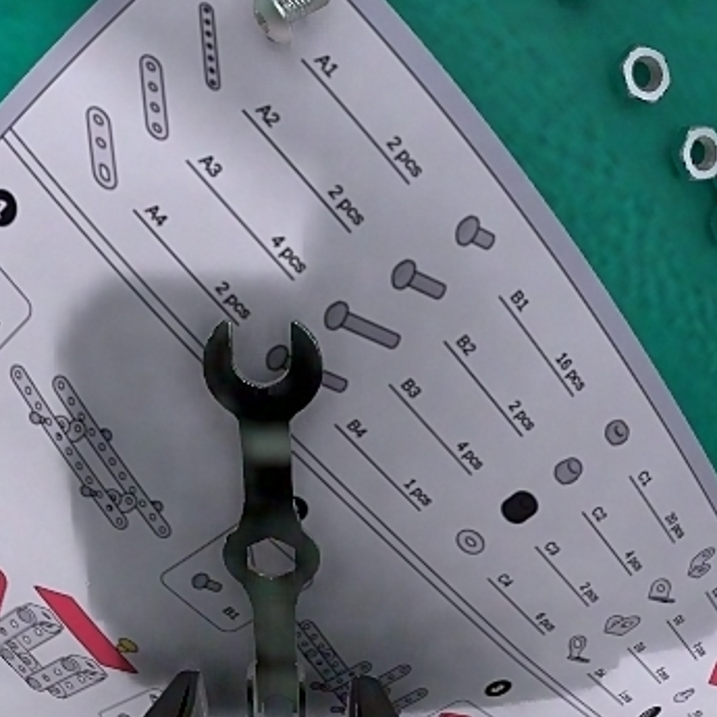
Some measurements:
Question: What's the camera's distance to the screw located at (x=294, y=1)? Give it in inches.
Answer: 2.2 inches

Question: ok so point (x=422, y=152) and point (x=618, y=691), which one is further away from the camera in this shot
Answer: point (x=618, y=691)

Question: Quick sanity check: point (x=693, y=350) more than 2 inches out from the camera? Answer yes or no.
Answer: yes

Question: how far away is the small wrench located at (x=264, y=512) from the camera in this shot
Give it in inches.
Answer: 3.2 inches

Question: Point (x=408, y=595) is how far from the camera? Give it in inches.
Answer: 3.6 inches

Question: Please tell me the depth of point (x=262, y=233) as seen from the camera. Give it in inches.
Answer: 2.7 inches

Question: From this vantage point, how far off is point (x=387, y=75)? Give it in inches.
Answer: 2.5 inches

